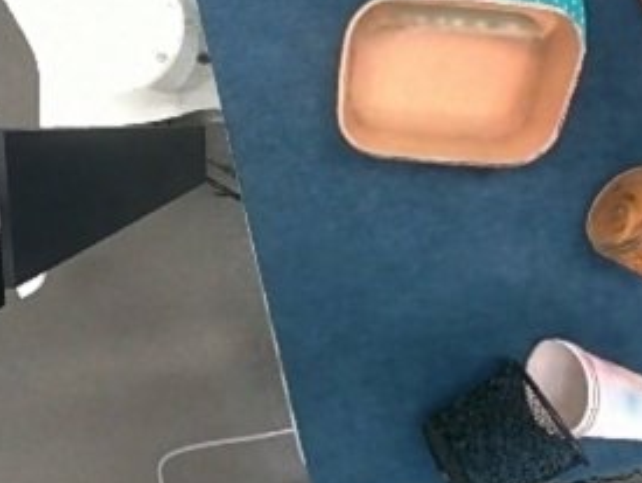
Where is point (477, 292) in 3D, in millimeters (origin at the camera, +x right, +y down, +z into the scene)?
(142, 37, 412)

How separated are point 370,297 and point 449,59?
21.5 centimetres

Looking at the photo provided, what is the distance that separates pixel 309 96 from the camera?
14.19 inches

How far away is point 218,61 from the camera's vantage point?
351 mm

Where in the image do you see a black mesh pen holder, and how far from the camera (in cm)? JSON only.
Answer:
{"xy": [435, 449], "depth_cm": 38.8}

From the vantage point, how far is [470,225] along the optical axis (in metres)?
0.394

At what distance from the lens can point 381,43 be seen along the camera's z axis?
0.317 meters

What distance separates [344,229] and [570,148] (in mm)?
210

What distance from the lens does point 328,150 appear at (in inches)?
14.71

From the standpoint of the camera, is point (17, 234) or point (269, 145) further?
point (17, 234)

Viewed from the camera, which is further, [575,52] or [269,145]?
[269,145]

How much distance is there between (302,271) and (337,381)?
10.9 cm

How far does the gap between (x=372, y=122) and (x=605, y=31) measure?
8.42 inches

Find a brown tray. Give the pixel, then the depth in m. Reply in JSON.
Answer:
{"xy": [489, 52], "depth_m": 0.320}

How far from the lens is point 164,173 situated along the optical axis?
779mm

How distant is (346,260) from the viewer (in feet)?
1.317

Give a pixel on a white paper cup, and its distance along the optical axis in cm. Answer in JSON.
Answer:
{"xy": [631, 395], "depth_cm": 37.9}

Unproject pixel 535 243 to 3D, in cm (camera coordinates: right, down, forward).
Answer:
(19.2, -0.6, 40.0)

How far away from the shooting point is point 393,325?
42.0 cm
